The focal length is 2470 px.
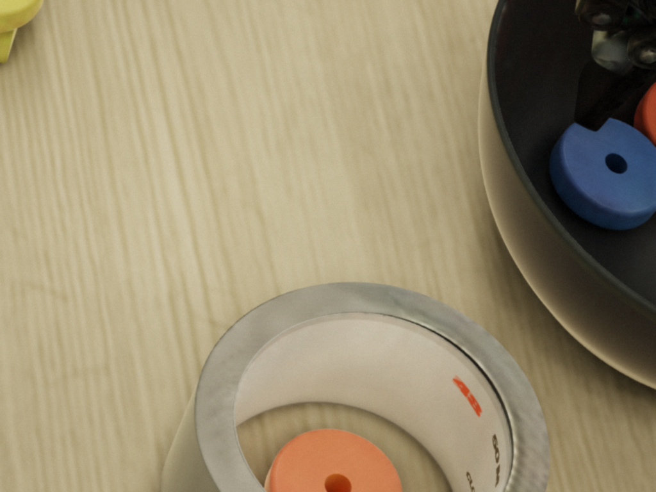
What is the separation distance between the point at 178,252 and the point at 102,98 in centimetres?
5.8

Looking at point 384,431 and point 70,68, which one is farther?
point 70,68

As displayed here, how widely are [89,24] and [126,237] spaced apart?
0.079 m

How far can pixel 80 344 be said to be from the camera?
692 mm

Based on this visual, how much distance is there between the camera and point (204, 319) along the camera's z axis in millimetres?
707

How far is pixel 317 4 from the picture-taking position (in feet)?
2.584

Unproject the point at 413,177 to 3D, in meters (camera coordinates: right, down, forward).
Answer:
(0.026, -0.021, 0.757)

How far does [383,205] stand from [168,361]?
92 millimetres

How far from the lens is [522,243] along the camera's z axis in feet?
2.277

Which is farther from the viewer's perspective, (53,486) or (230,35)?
(230,35)

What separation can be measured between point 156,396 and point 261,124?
10.6 cm

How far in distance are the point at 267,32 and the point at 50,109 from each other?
0.259ft

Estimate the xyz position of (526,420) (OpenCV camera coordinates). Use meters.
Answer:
(0.053, 0.046, 0.655)

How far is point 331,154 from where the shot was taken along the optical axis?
2.473ft

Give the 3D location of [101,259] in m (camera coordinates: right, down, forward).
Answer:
(-0.065, 0.004, 0.710)

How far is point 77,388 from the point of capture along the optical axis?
683 mm

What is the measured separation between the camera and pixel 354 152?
2.481 feet

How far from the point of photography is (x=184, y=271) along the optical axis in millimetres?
715

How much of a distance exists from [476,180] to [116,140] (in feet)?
0.369

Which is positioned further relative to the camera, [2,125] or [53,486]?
[2,125]

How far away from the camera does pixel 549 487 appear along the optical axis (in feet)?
2.309
